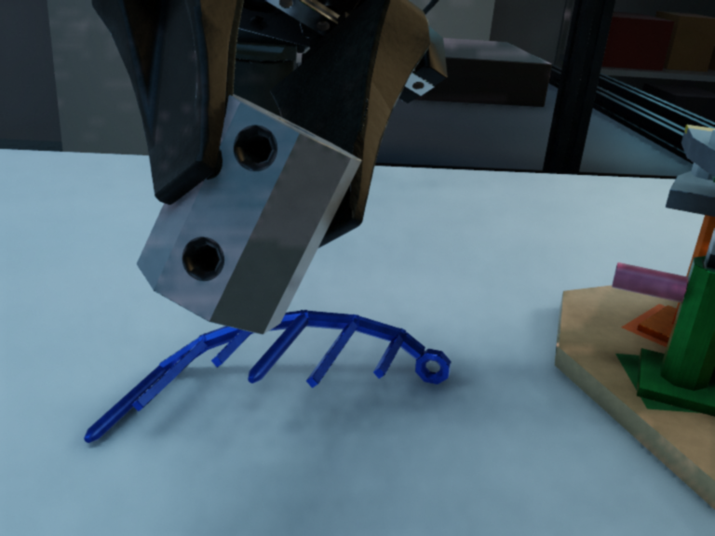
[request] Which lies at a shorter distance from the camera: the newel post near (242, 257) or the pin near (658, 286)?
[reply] The newel post
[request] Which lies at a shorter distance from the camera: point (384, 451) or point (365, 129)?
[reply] Point (365, 129)
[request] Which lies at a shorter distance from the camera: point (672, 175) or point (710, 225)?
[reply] Point (710, 225)
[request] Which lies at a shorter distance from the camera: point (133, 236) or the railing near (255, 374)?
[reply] The railing near (255, 374)
